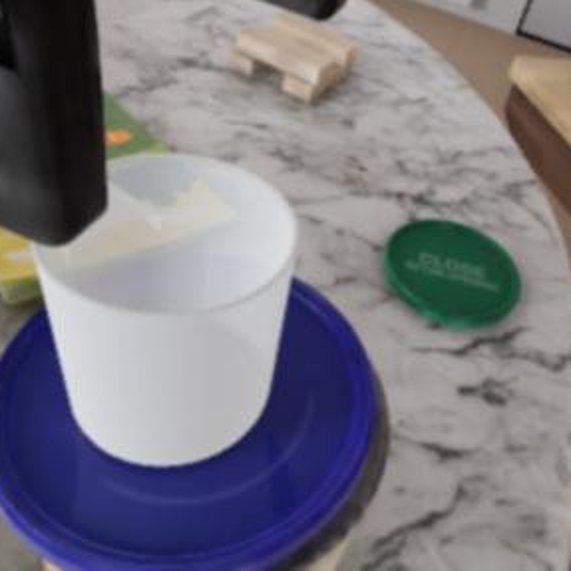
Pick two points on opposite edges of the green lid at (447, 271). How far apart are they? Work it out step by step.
True size: about 8.6 cm
Endpoints: (387, 241), (516, 306)
Size in the image = sqrt((516 - 387)^2 + (306 - 241)^2) = 144 px
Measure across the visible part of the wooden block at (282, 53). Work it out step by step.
True size: about 7.9 cm
Endpoints: (239, 33), (329, 75)
Size in the image = sqrt((329 - 239)^2 + (75 - 33)^2) = 99 px
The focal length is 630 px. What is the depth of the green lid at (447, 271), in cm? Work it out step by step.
Depth = focal length * true size / size in the image = 630 * 8.6 / 144 = 37.6 cm
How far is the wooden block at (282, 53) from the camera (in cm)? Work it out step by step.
Depth = focal length * true size / size in the image = 630 * 7.9 / 99 = 50.3 cm
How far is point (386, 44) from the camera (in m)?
0.614
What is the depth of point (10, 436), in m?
0.128
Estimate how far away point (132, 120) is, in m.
0.414
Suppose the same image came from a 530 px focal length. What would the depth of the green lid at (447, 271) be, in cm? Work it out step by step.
Depth = focal length * true size / size in the image = 530 * 8.6 / 144 = 31.7 cm
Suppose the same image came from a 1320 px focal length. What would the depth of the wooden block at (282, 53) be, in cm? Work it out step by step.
Depth = focal length * true size / size in the image = 1320 * 7.9 / 99 = 105.3 cm
